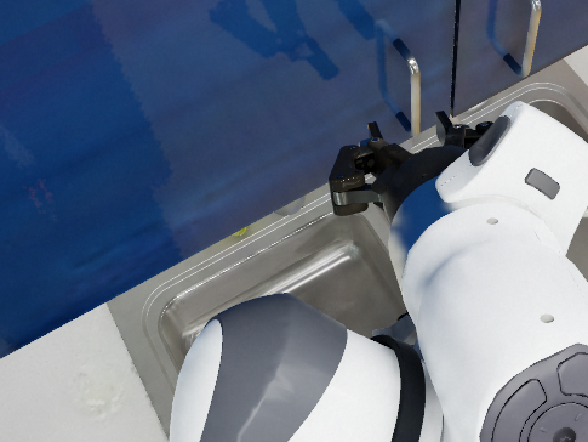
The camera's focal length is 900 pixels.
What's the distance from my viewpoint to pixel 121,143, in mm? Digits only. 595
Please compare pixel 93,409 and pixel 437,187 and say which is nearer to the camera. pixel 437,187
What's the depth to pixel 380,363, in mm? Digits only. 432
Is pixel 581,75 less than 900 mm from the camera? No
Work out how far pixel 511,321 is from the camera's viewpoint. (in mm) Digits only. 376
